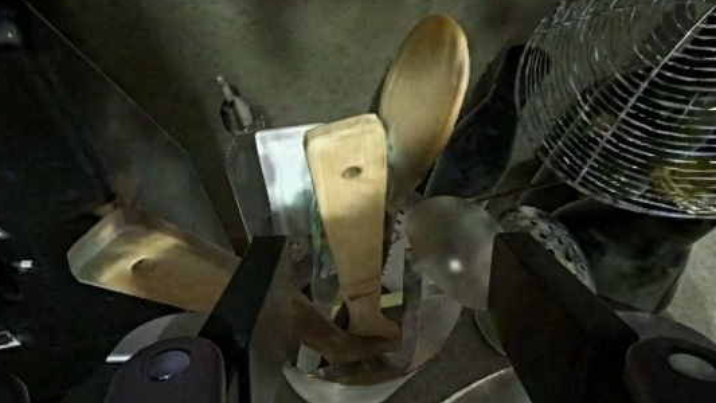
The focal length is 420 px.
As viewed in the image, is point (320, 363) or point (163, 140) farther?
point (320, 363)

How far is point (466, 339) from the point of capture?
392mm

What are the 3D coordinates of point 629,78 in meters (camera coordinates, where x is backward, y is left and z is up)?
(-0.291, -0.188, 0.086)

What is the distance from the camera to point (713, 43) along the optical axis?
0.796 ft

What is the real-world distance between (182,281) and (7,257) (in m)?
0.056

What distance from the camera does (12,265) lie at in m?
0.143

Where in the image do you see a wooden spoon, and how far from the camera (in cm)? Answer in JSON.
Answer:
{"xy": [423, 112], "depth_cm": 18.0}

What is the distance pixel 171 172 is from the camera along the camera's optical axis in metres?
0.201

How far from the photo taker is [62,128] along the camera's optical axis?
0.362 feet

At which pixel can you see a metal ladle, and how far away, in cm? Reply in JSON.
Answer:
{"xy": [443, 246], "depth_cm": 17.5}

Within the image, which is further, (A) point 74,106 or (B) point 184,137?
(B) point 184,137

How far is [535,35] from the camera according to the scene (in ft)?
0.709

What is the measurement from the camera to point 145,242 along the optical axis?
130 millimetres

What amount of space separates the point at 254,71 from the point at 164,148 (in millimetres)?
80

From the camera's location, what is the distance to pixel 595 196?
19.2 centimetres

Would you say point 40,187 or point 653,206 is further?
point 653,206

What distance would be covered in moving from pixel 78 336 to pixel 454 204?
174 mm

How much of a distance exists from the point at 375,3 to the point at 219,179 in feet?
0.609

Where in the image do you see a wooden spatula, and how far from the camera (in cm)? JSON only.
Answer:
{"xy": [353, 175], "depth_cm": 14.6}

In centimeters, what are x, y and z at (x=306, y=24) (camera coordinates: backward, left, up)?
(-22.8, 2.9, 9.9)
